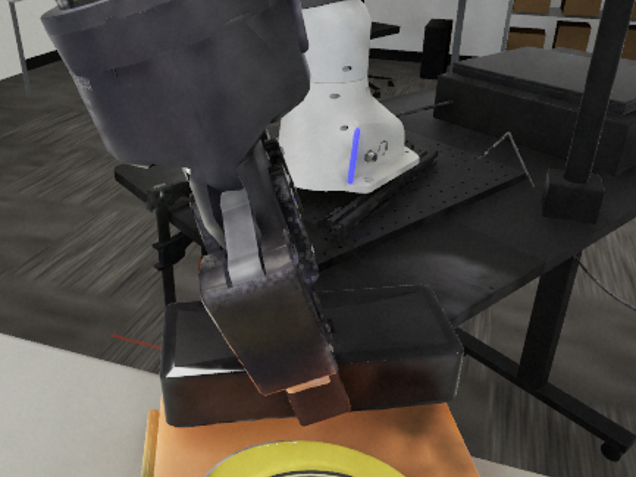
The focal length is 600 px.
[request] Compute the depth of pixel <363, 191> in camera coordinates. Use meters. Round it.
[reply] Measured from the camera, pixel <363, 191> is 0.79 m away.
[request] Which of pixel <342, 28> and pixel <256, 288> is at the greater distance from the camera?
[reply] Between pixel <256, 288> and pixel <342, 28>, the one that lies farther from the camera is pixel <342, 28>.
[request] Between pixel <134, 37> and pixel <372, 198>, which is further from where the shot was taken?
[reply] Between pixel <372, 198> and pixel <134, 37>, the object deeper in the scene is pixel <372, 198>.
[request] Checking: how far is pixel <525, 358> from my camera right now (meters)? Round it.
[reply] Along the camera's viewing axis, pixel <525, 358> is 1.75 m out.
[request] How far away from the viewer does pixel <616, 143> sit (meters)? Round it.
[reply] The estimated depth of pixel <616, 143> from the camera is 0.97 m.
